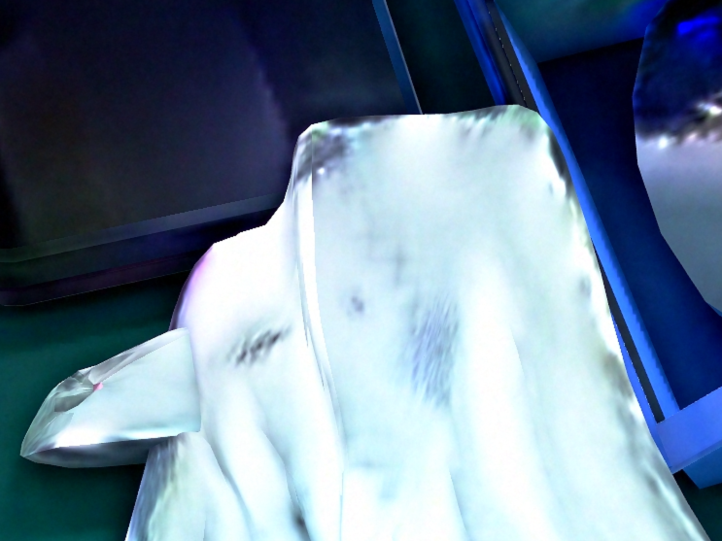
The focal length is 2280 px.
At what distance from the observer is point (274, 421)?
461 mm

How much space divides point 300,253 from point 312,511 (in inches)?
2.16

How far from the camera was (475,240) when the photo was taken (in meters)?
0.440

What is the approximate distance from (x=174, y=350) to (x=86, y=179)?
44 millimetres

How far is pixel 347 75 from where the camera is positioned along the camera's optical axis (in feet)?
1.650

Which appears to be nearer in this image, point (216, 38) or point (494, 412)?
point (494, 412)

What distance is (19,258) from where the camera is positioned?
47.9 centimetres

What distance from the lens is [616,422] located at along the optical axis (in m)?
0.413

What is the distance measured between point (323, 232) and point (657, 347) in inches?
3.24

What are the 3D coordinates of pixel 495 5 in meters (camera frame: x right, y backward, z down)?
(0.029, -0.497, -0.058)

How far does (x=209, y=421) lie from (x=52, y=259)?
5.0 cm

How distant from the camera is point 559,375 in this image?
0.417 meters

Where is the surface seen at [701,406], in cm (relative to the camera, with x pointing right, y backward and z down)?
(6.7, -44.6, 2.7)

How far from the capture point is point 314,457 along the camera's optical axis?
1.482 ft

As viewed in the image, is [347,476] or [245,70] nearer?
[347,476]

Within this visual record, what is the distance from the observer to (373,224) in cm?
46.6

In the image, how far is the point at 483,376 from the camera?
1.392ft

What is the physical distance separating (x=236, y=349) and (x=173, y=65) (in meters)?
0.072

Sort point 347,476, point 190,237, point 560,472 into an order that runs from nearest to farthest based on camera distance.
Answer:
point 560,472
point 347,476
point 190,237

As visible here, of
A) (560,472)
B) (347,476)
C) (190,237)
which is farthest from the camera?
(190,237)

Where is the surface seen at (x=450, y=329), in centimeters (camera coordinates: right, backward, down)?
(1.7, -43.6, 1.1)

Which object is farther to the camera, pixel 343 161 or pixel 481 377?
pixel 343 161

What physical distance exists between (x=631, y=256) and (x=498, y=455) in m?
0.103
